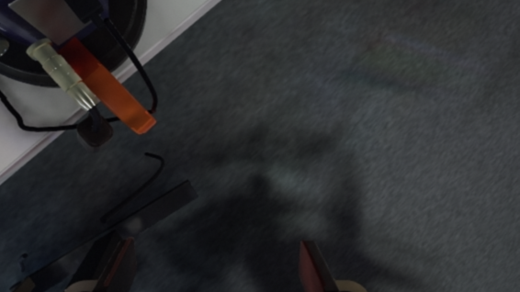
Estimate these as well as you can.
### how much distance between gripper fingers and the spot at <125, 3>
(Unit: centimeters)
20.7

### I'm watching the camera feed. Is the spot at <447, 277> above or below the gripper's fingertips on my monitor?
below

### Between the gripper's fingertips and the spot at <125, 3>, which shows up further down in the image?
the gripper's fingertips

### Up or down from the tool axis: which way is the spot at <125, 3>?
up

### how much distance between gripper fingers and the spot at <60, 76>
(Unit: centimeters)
15.4

